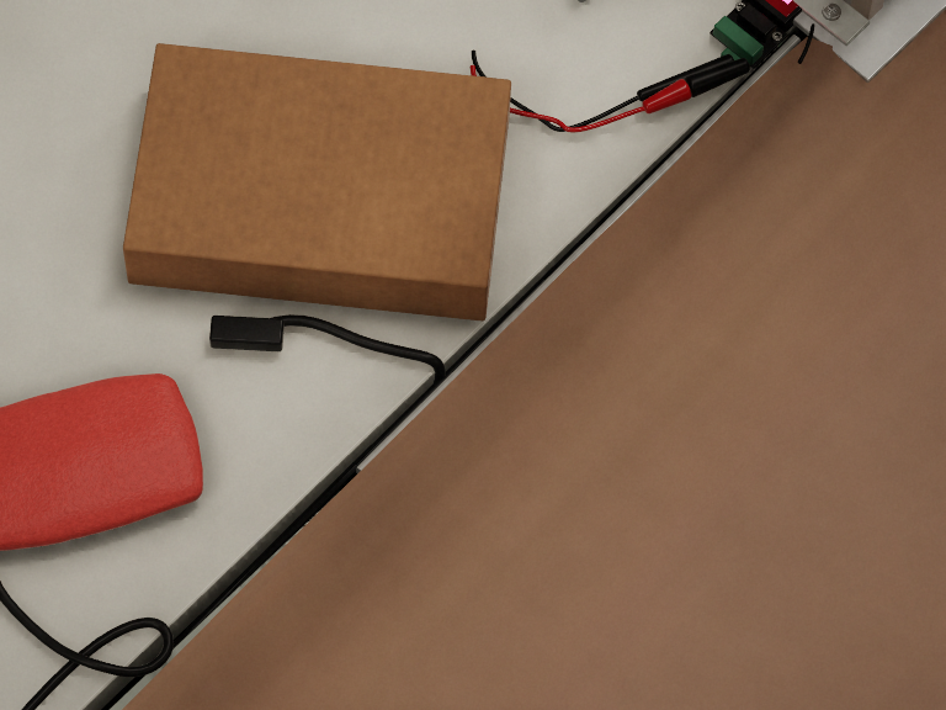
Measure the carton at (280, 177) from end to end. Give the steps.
Physical size ≈ 20.1 cm
Opposite edges: (136, 162), (500, 200)
Size in pixels = √((500 - 136)² + (200 - 162)²) = 366 px
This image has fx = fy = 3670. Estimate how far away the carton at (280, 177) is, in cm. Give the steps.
Depth = focal length · physical size / size in pixels = 3670 · 20.1 / 366 = 201.5 cm
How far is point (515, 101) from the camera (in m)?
2.081
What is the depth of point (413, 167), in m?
2.019
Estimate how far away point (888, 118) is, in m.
2.084
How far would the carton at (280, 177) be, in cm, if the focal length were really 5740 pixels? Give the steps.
Depth = focal length · physical size / size in pixels = 5740 · 20.1 / 366 = 315.2 cm
